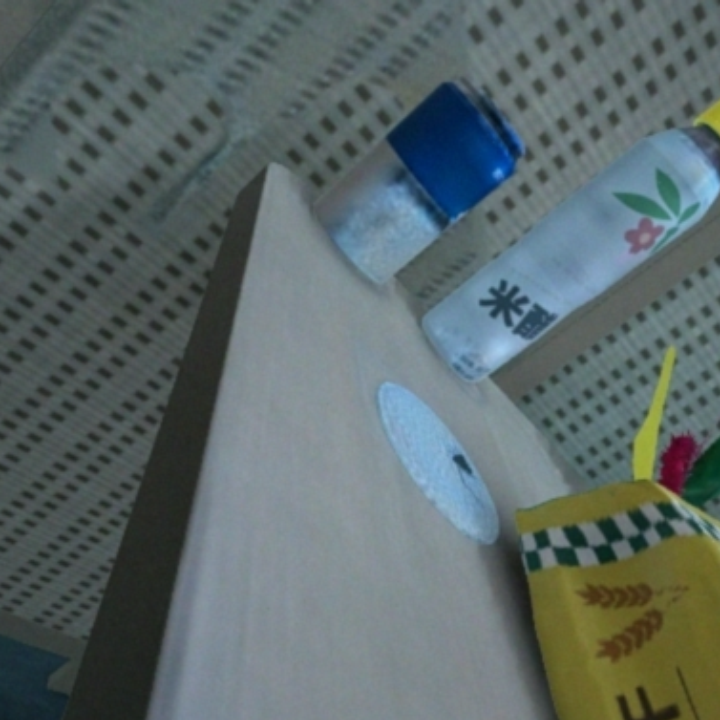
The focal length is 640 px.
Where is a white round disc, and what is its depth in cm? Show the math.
Position in the image: (449, 484)
Edges: (384, 384), (490, 543)
Size in pixels = sqrt((490 - 384)^2 + (543 - 384)^2) = 191 px
Physical size ≈ 7.2 cm
Depth = focal length * physical size / size in pixels = 640 * 7.2 / 191 = 24.1 cm
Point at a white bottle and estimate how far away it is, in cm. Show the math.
Position in the image: (503, 295)
Edges: (552, 210), (611, 284)
Size in pixels = sqrt((611 - 552)^2 + (284 - 210)^2) = 95 px
Physical size ≈ 5.5 cm
Depth = focal length * physical size / size in pixels = 640 * 5.5 / 95 = 37.1 cm
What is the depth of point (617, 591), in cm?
21.1
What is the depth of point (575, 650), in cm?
19.9
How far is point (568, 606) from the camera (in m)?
0.210
